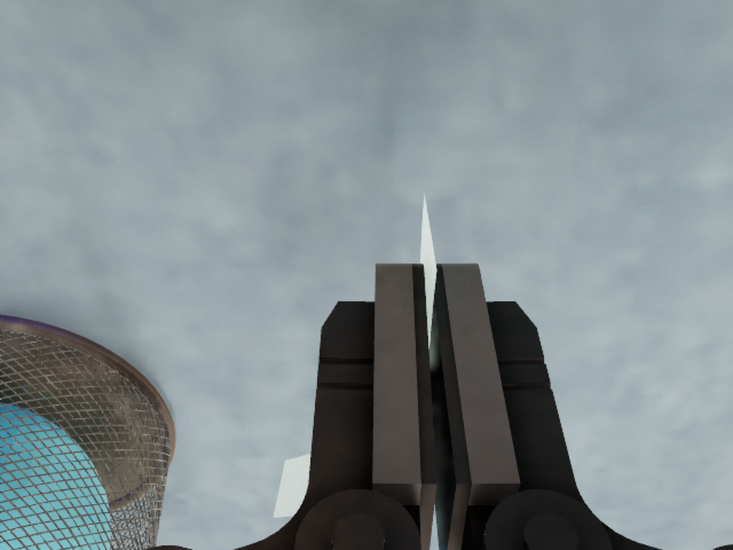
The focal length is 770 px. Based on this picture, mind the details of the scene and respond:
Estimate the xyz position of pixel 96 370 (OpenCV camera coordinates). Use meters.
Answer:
(-0.062, 0.022, 0.179)

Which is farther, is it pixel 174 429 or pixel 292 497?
pixel 174 429

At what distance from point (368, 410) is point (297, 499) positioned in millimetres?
54

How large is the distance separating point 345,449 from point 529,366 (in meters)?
0.026

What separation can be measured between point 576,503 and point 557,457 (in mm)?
10

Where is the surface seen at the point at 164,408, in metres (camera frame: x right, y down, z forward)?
(-0.049, 0.032, 0.187)

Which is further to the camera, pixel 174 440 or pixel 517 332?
pixel 174 440

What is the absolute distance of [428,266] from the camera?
0.102 meters

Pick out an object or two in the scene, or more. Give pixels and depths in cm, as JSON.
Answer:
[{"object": "mesh pen cup", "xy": [72, 401], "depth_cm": 18.5}]

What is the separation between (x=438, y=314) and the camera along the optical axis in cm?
9.8

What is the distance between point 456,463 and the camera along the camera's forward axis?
0.266ft

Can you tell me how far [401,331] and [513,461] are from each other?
0.072ft

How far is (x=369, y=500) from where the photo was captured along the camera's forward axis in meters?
0.077

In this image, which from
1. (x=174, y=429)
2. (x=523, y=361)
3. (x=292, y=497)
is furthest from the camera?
(x=174, y=429)

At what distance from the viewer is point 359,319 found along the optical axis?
0.337 feet

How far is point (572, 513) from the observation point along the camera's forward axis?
0.076 metres

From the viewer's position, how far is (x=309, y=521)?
2.96 inches

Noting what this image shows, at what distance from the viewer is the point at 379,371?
9.1 cm
